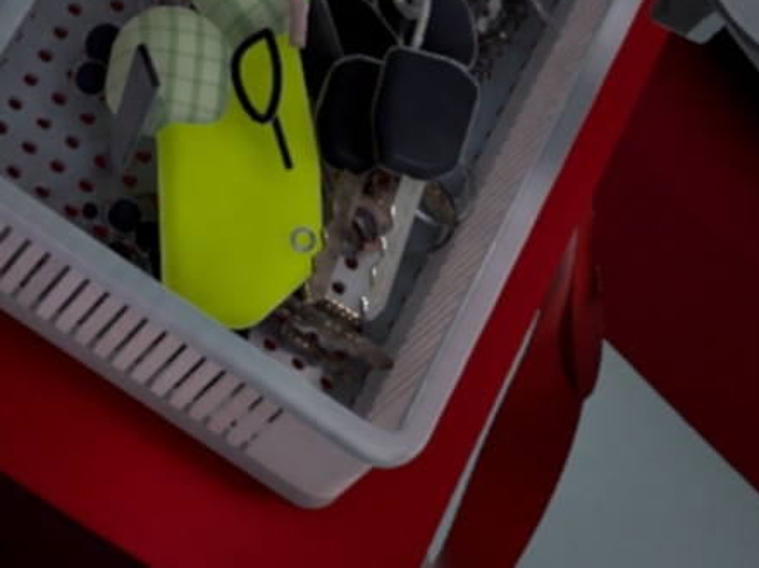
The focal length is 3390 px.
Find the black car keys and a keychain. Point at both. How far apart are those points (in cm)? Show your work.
Black car keys: at (396, 117), depth ≈ 89.8 cm
Keychain: at (221, 255), depth ≈ 87.5 cm
Difference across the image ≈ 5.8 cm
Depth difference = 89.8 − 87.5 = 2.3 cm
Distance = √(difference across the image² + depth difference²) = √(5.8² + 2.3²) = 6.2 cm
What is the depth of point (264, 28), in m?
0.894
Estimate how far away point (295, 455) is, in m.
0.877
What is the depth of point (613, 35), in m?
0.947
